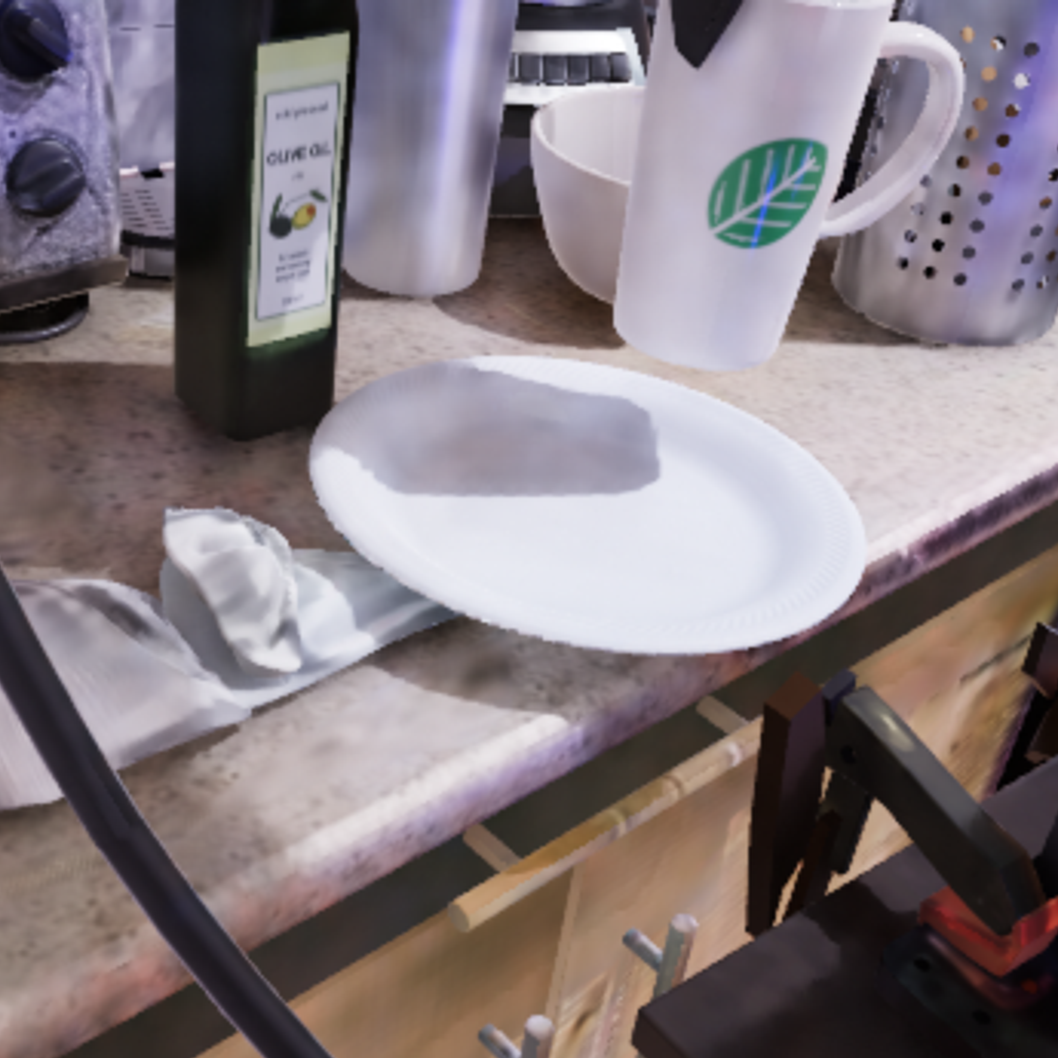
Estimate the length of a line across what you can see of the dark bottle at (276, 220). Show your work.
Actual size: about 7.1 cm
Opposite edges: (175, 219), (345, 221)
Size in pixels = sqrt((345 - 175)^2 + (221 - 219)^2) = 170 px
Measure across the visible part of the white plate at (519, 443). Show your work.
Actual size: about 21.7 cm
Opposite edges: (309, 449), (864, 560)
Size in pixels = sqrt((864 - 309)^2 + (560 - 449)^2) = 566 px
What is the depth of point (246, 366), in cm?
66.1
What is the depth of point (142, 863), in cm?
13.1
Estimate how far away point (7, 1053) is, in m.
0.435
